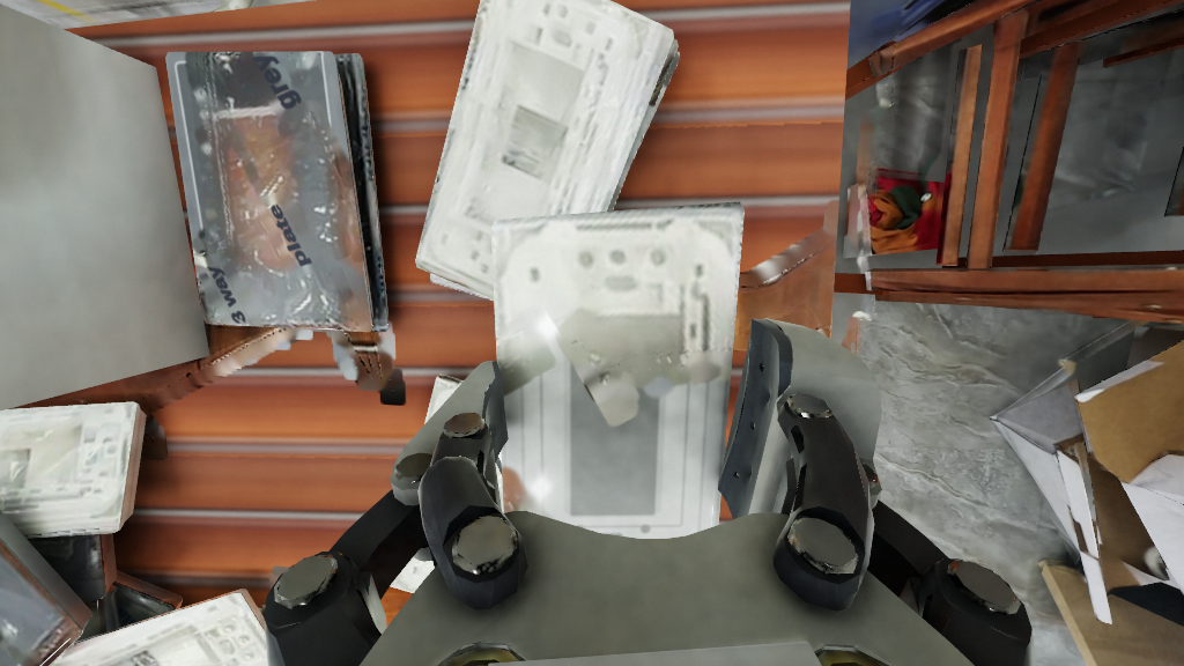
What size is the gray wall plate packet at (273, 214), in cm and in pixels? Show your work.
Actual size ≈ 12.4 cm
Edges: (251, 52), (289, 328)
Size in the image = √((289 - 251)² + (328 - 52)²) = 279 px
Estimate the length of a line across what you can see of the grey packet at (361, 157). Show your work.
Actual size ≈ 13.2 cm
Edges: (348, 53), (385, 331)
Size in the image = √((385 - 348)² + (331 - 53)²) = 280 px
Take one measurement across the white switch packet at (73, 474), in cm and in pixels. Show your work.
Actual size ≈ 6.9 cm
Edges: (70, 405), (77, 535)
Size in the image = √((77 - 70)² + (535 - 405)²) = 130 px
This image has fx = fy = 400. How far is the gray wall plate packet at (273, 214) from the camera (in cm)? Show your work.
Distance = focal length · actual size / size in the image = 400 · 12.4 / 279 = 17.8 cm
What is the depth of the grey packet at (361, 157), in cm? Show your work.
Distance = focal length · actual size / size in the image = 400 · 13.2 / 280 = 18.9 cm
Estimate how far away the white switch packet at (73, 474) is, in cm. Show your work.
Distance = focal length · actual size / size in the image = 400 · 6.9 / 130 = 21.2 cm
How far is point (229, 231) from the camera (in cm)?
19.0
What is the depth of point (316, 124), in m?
0.180
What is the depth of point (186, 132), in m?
0.185
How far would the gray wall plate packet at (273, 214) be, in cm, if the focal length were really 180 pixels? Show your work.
Distance = focal length · actual size / size in the image = 180 · 12.4 / 279 = 8.0 cm
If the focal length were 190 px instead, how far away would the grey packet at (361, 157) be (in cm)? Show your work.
Distance = focal length · actual size / size in the image = 190 · 13.2 / 280 = 9.0 cm
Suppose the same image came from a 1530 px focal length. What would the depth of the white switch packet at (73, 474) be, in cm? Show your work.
Distance = focal length · actual size / size in the image = 1530 · 6.9 / 130 = 81.2 cm
